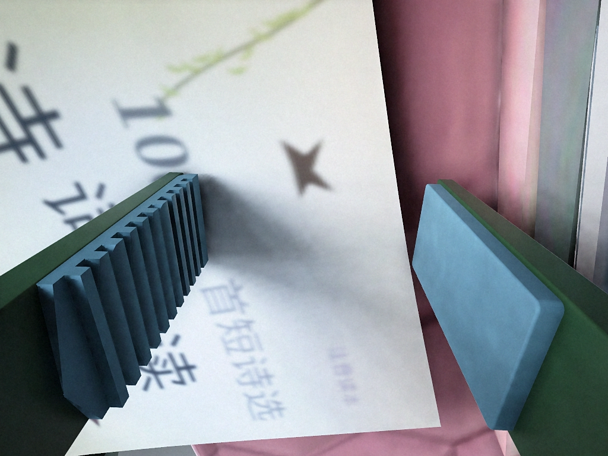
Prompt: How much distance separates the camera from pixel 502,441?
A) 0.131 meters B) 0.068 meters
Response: A

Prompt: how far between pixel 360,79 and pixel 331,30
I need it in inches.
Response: 0.4 inches

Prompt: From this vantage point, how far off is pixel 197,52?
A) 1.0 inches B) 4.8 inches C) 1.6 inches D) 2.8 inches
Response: D

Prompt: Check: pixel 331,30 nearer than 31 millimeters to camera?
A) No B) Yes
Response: A

